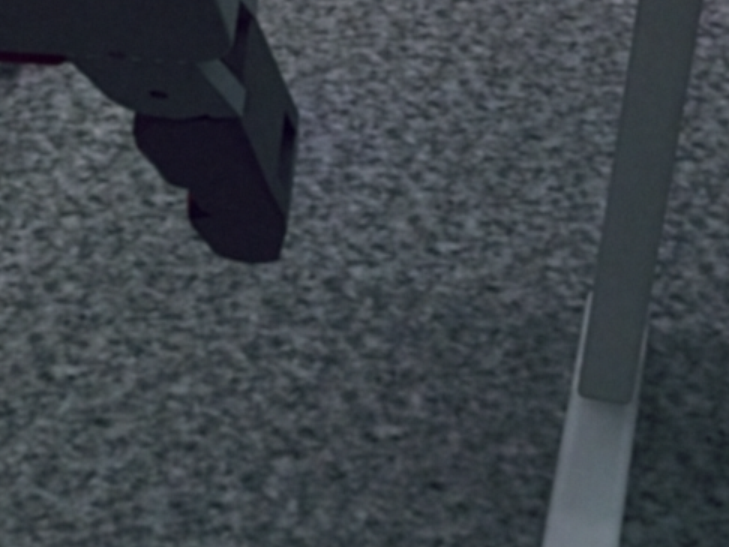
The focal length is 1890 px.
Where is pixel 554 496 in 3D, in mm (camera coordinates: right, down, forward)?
(128, 150, 1277)

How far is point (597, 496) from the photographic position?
1.278m

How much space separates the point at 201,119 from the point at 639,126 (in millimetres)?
706

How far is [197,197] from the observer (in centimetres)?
62.8

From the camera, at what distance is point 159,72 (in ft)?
1.741

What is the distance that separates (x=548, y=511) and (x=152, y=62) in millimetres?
796

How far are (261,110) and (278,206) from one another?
0.046 meters

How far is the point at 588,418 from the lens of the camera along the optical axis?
1344 mm

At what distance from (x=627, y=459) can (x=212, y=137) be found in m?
0.792

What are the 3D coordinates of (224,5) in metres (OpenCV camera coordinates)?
(-0.037, -0.070, 0.490)

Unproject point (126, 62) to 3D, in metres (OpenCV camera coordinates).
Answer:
(-0.067, -0.059, 0.526)

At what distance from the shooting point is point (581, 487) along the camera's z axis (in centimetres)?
128.4

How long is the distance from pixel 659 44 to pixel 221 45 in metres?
0.729

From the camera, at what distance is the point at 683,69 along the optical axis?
1.199 metres

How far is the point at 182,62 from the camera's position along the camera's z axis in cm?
51.7

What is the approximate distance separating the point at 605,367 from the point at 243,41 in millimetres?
814

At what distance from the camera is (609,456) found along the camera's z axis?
4.306ft

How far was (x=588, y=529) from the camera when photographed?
125.1cm
